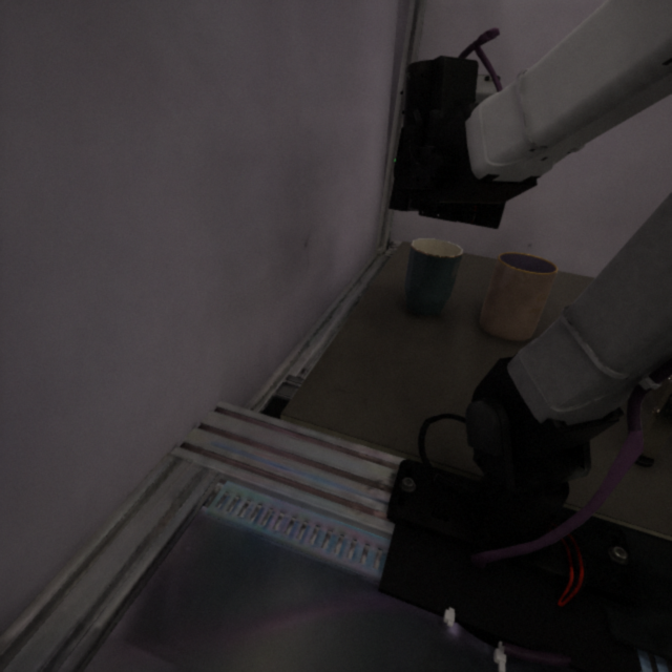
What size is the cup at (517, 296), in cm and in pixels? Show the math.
True size: about 14.1 cm
Endpoints: (504, 339), (530, 255)
Size in the image = sqrt((530 - 504)^2 + (339 - 255)^2) = 88 px
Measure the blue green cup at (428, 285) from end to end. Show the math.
True size: about 13.2 cm
Endpoints: (423, 315), (438, 239)
Size in the image = sqrt((438 - 423)^2 + (315 - 239)^2) = 77 px
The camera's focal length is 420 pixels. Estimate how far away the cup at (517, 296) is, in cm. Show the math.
Distance from the camera = focal length * true size / size in the image = 420 * 14.1 / 88 = 67.3 cm
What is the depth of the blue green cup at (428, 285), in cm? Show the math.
Distance from the camera = focal length * true size / size in the image = 420 * 13.2 / 77 = 72.0 cm
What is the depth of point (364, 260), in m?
1.013
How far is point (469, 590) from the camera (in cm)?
32.3
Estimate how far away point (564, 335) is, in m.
0.266
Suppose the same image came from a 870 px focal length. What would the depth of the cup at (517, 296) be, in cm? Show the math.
Distance from the camera = focal length * true size / size in the image = 870 * 14.1 / 88 = 139.4 cm
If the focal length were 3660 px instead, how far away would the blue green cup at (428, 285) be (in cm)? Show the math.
Distance from the camera = focal length * true size / size in the image = 3660 * 13.2 / 77 = 627.4 cm
